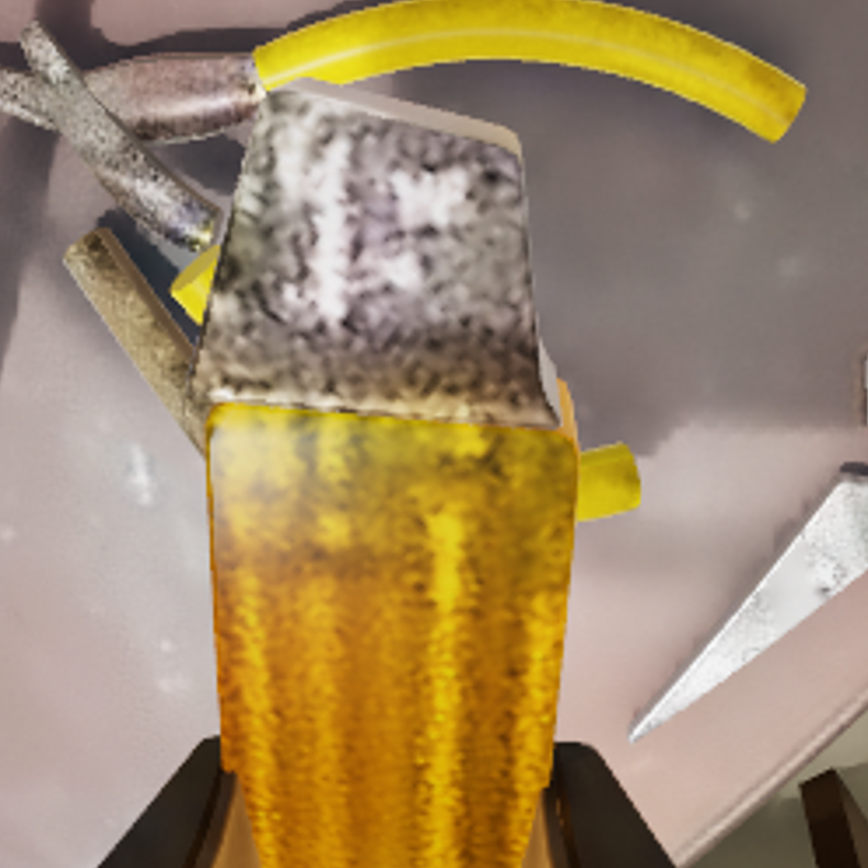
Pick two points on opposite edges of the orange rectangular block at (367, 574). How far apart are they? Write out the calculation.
Actual span ≈ 2.4 cm
Opposite edges: (210, 589), (573, 555)
Span in the image = √((573 - 210)² + (589 - 555)²) = 365 px
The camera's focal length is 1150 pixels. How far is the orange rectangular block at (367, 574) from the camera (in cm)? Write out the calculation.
Depth = focal length × actual span / span in the image = 1150 × 2.4 / 365 = 7.6 cm
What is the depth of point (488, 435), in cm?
7.0
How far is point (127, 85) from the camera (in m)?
0.15
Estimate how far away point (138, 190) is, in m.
0.14
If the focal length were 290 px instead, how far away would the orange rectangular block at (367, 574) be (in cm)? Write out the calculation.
Depth = focal length × actual span / span in the image = 290 × 2.4 / 365 = 1.9 cm
